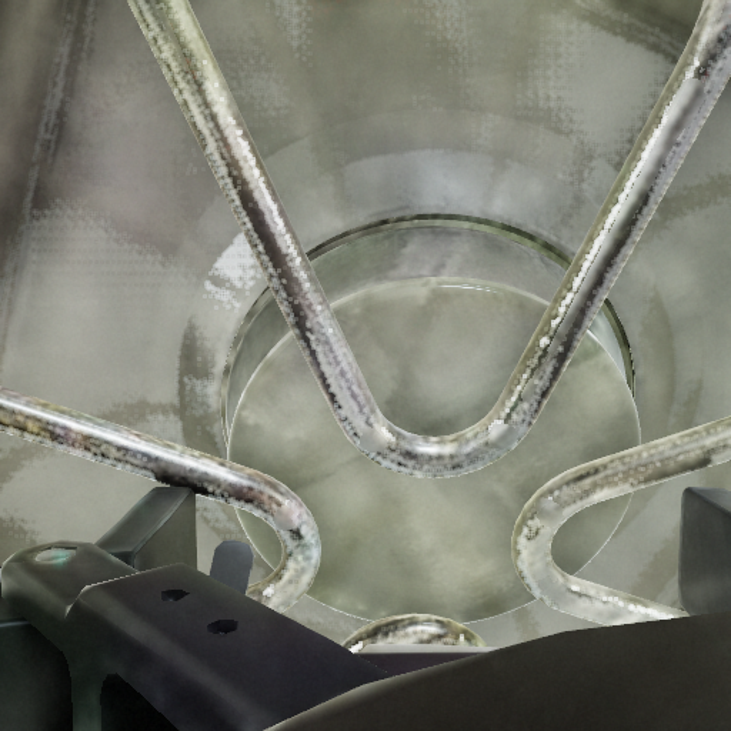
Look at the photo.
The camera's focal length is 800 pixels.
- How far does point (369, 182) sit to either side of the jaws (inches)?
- 0.5 inches left
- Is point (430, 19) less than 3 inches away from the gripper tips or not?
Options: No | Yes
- No
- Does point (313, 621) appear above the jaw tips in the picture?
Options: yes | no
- no
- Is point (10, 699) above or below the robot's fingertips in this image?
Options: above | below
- below
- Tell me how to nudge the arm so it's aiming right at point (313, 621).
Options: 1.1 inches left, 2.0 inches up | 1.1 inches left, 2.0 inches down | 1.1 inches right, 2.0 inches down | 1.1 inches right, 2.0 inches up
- 1.1 inches left, 2.0 inches down
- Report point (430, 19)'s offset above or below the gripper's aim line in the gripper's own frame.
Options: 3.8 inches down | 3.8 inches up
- 3.8 inches up
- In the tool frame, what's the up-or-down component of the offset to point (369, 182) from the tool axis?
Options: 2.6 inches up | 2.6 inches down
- 2.6 inches up
